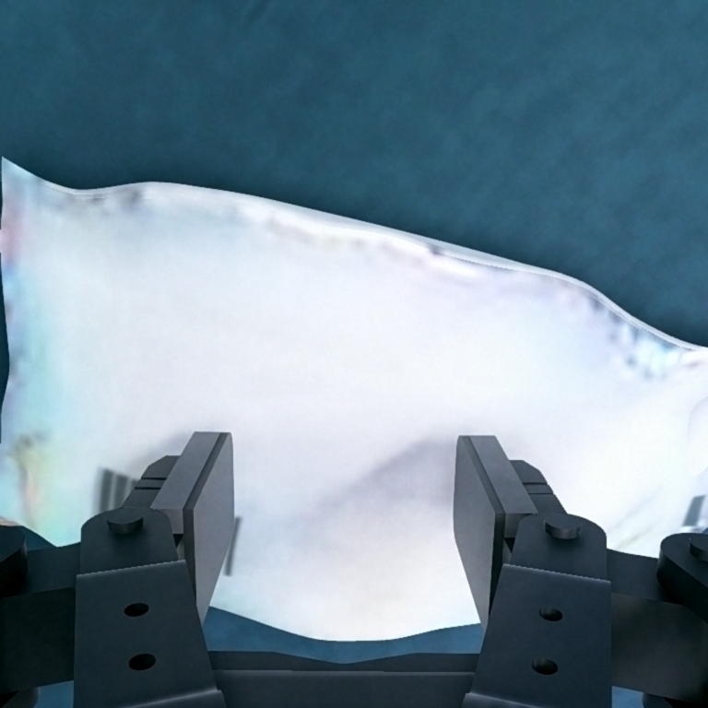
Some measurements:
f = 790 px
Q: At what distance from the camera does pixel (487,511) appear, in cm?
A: About 12.5 cm.
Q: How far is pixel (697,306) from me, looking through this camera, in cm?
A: About 18.1 cm from the camera.
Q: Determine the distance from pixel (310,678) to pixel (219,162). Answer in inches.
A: It's about 4.5 in.
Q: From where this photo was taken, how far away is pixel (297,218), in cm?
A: Looks like 14.5 cm.
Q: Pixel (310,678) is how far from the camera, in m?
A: The camera is 0.081 m from pixel (310,678).
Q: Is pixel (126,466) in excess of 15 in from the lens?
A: no
